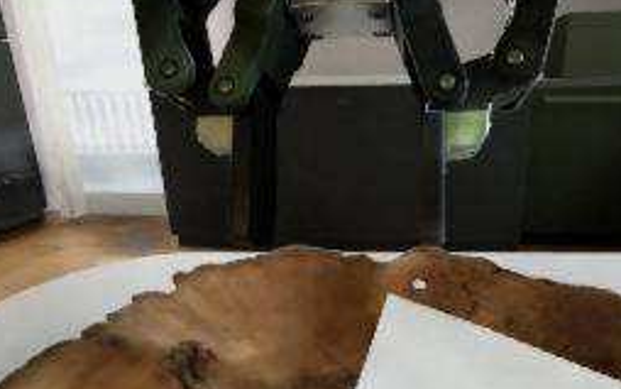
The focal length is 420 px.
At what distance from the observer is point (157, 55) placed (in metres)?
0.134

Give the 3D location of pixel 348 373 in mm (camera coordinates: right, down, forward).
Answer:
(18, 71, 164)

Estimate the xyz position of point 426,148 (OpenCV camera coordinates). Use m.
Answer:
(0.034, -0.013, 0.111)

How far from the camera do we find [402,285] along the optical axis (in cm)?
19.1

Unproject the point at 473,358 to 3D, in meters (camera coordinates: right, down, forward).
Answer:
(0.036, 0.035, 0.083)

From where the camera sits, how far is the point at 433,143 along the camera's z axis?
11.1 centimetres

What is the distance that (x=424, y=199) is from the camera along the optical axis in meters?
0.109

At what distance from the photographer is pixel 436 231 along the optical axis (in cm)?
10.7

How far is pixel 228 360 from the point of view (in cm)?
16.9

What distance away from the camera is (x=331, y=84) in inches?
79.37

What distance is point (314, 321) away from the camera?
0.186 metres

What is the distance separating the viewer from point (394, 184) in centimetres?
206.4
